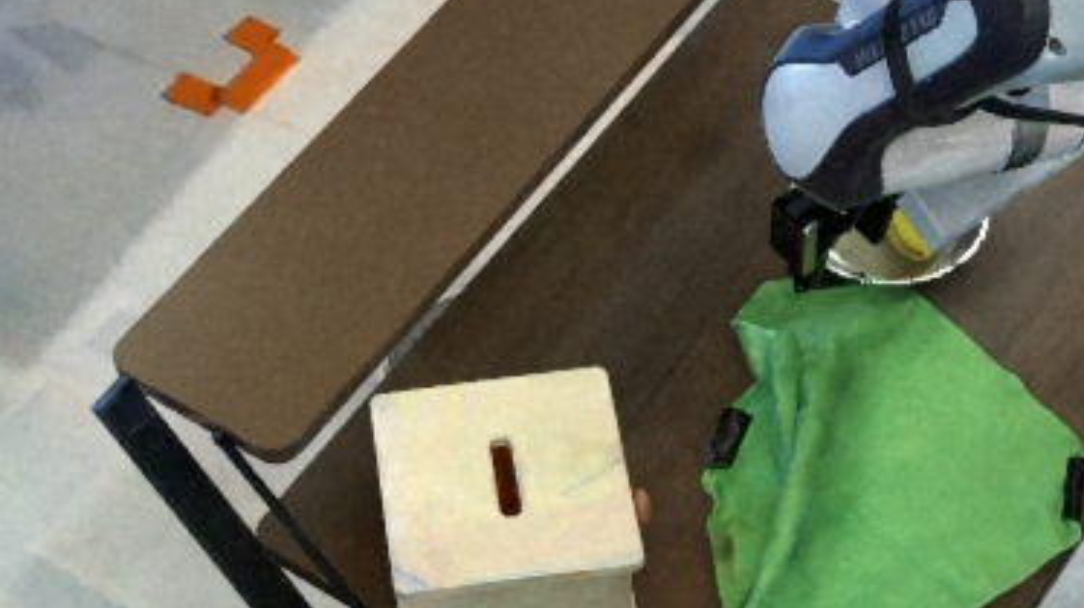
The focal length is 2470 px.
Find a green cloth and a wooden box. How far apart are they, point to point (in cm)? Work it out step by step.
Green cloth: pixel (905, 496), depth: about 159.7 cm
Wooden box: pixel (505, 583), depth: about 147.0 cm
Gap in the image plane: about 27.3 cm
Depth gap = 159.7 - 147.0 = 12.7 cm
Straight-line distance = sqrt(gap in the image plane^2 + depth gap^2) = sqrt(27.3^2 + 12.7^2) = 30.1 cm
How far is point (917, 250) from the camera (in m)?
1.693
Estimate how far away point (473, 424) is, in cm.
153.9
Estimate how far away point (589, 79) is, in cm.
168.4
